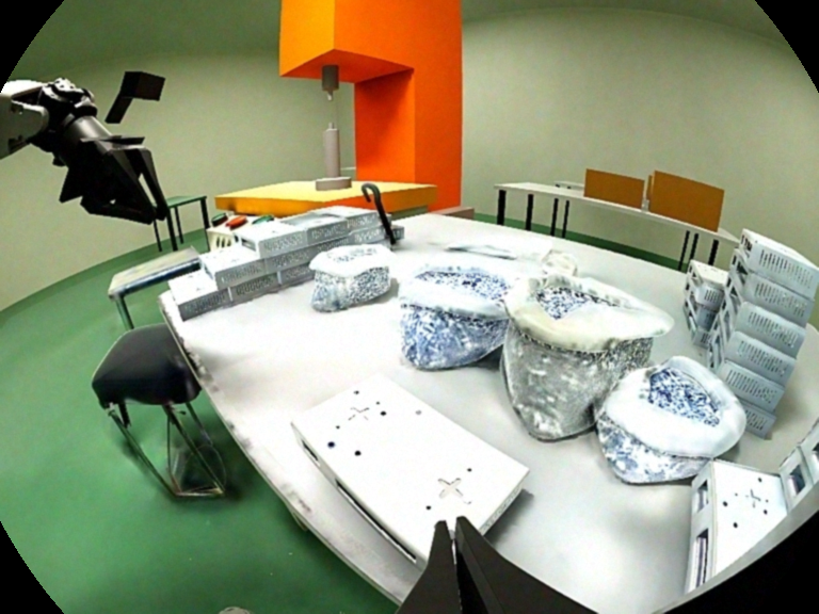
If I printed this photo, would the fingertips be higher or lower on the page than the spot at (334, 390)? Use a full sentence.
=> In the photo, the fingertips appear lower than the spot at (334, 390).
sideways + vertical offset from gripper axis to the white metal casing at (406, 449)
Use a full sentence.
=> Aligning the claw with the white metal casing at (406, 449) in the gripper's own frame takes 1.7cm left and 1.0cm down.
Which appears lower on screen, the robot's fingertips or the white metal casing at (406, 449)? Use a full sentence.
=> In the image, the robot's fingertips appear lower than the white metal casing at (406, 449).
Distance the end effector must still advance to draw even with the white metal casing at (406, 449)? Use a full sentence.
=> Depth-wise, along the approach, the white metal casing at (406, 449) lies in front of the fingers by 7.6cm.
